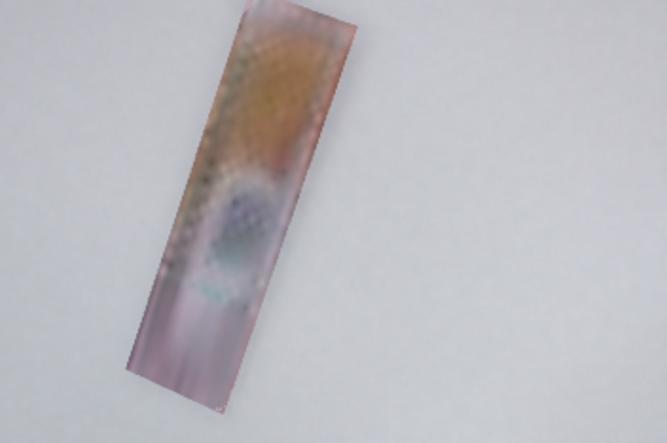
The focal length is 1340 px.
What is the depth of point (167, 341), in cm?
39.1
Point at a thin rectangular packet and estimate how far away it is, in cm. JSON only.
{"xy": [241, 173], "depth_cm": 37.9}
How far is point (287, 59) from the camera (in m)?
0.374
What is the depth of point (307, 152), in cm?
37.5
